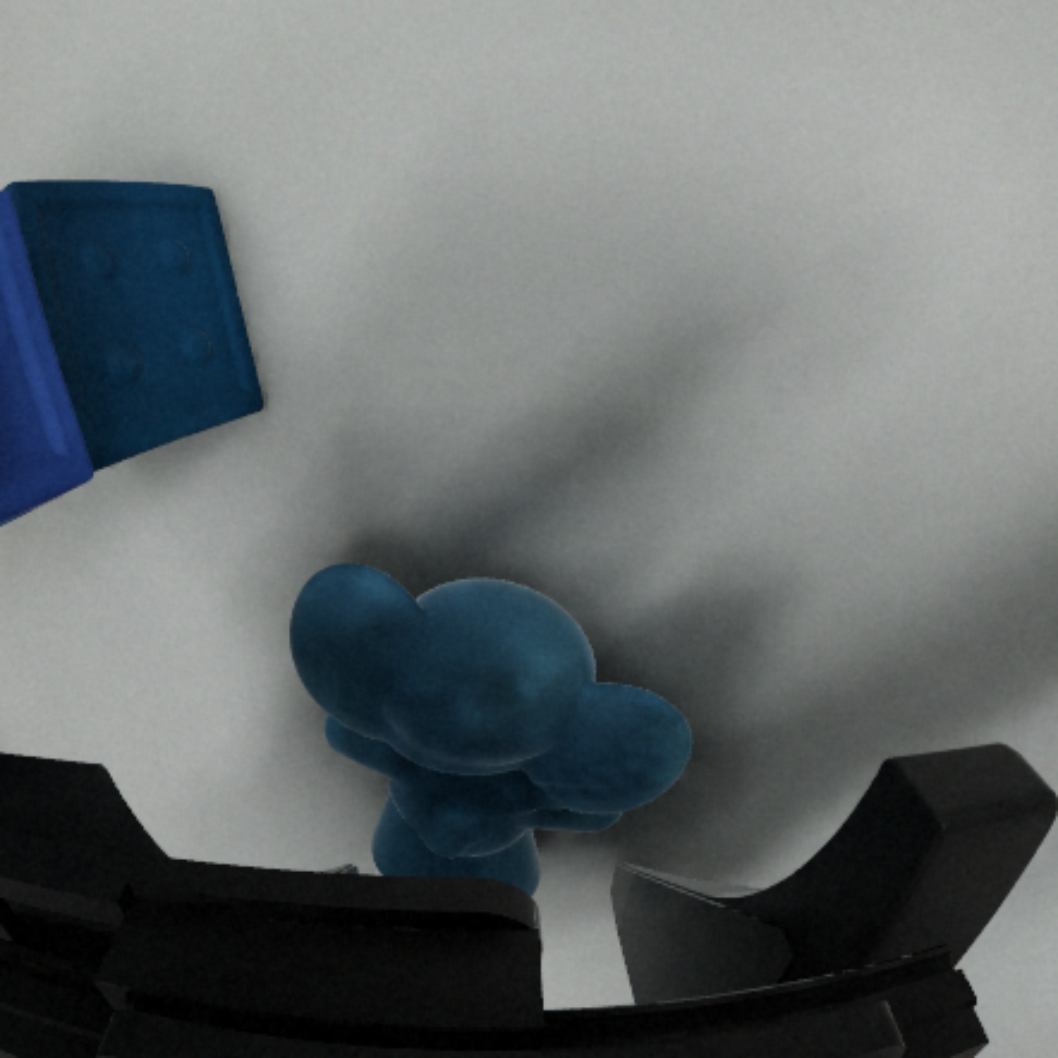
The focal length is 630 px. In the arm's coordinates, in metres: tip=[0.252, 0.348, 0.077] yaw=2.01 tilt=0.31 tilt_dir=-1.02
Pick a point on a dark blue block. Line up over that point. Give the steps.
Dark blue block: at (154, 300)
Spot straight below the gripper: (505, 833)
Gap right in the picture ≈ -0.062 m
Gap up in the picture ≈ 0.140 m
Picture right, in the arm's axes = (cos(yaw), sin(yaw)) = (cos(2.01), sin(2.01)) = (-0.425, 0.905)
Picture up, in the arm's axes = (-sin(yaw), cos(yaw)) = (-0.905, -0.425)
Move = gap right * picture right + gap up * picture up = -0.062 * (-0.425, 0.905) + 0.140 * (-0.905, -0.425) = (-0.100, -0.116) m
Goal = tip + move = (0.252, 0.348) + (-0.100, -0.116) = (0.152, 0.232) m
Length of the move = sqrt((-0.100)^2 + (-0.116)^2) = 0.153 m
Lined up already (within 0.02 m)? 0.153 >= 0.02, so no
